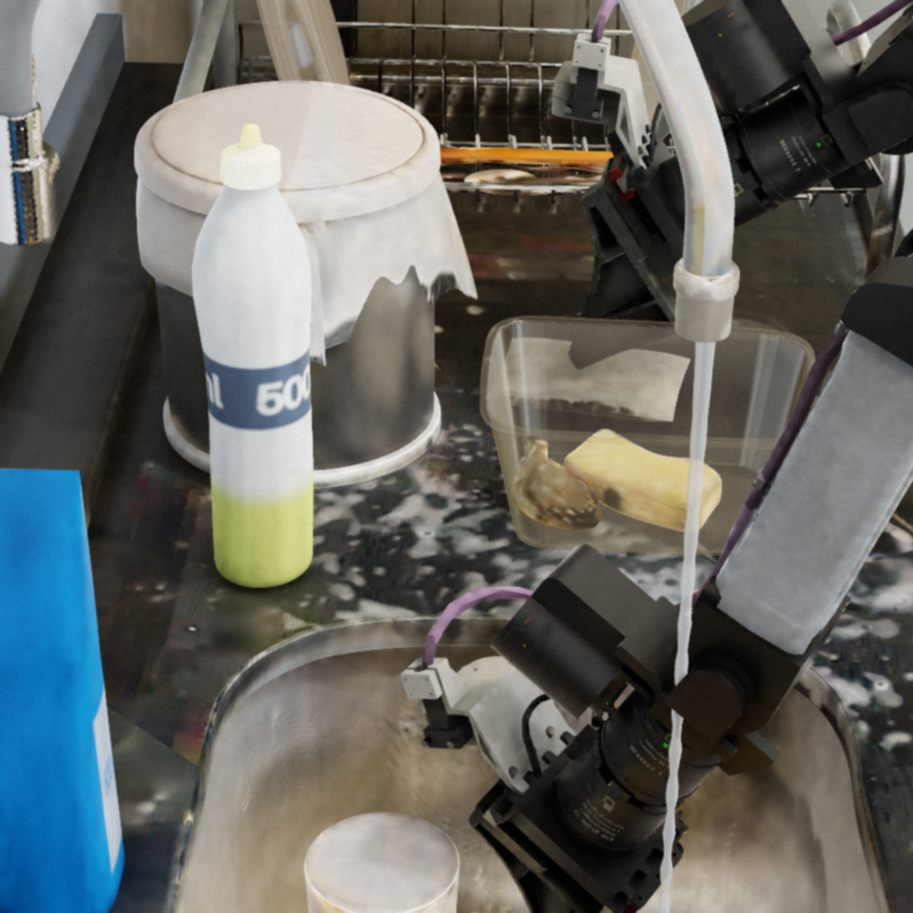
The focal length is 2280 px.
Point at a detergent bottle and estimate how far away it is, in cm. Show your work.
Pixel: (266, 445)
Endpoints: (203, 358), (309, 352)
Apparent size = √((309 - 203)² + (358 - 352)²) = 106 px
Real size ≈ 5.6 cm
Distance = focal length × real size / apparent size = 2280 × 5.6 / 106 = 120.5 cm
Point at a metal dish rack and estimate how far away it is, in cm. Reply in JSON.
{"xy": [475, 80], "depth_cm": 174.9}
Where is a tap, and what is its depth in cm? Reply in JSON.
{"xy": [703, 163], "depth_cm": 94.2}
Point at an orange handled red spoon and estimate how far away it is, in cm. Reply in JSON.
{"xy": [465, 158], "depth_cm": 153.1}
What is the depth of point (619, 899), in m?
1.189
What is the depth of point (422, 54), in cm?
187.1
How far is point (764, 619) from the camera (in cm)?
106.3
